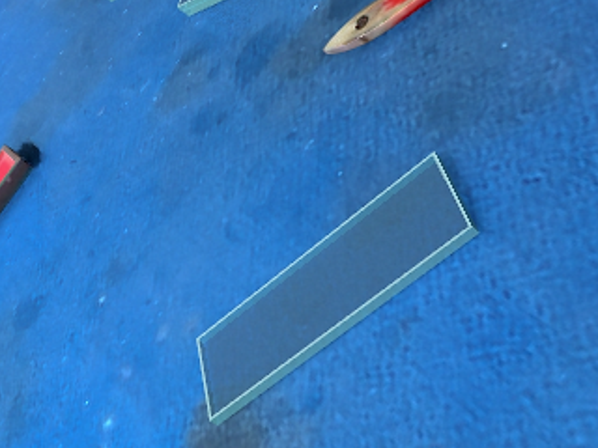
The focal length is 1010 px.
Find the depth of the red handled brush at x=357, y=28. (in cm)
51.1 cm.

Find the depth of pixel x=370, y=27. (in cm)
49.9 cm.

Find the depth of pixel x=468, y=170. (in cm)
40.8 cm.

Find the depth of pixel x=14, y=275. (in cm)
64.0 cm.

Find the depth of pixel x=367, y=322. (in cm)
40.2 cm.

Find the depth of pixel x=228, y=73. (in cm)
58.9 cm.

How far off is pixel x=232, y=45 from whoever took this picture? (in cm)
60.4 cm.

Measure how far pixel x=14, y=275 and the red handled brush at x=357, y=28 are from each other. (in cm)
27.8 cm.

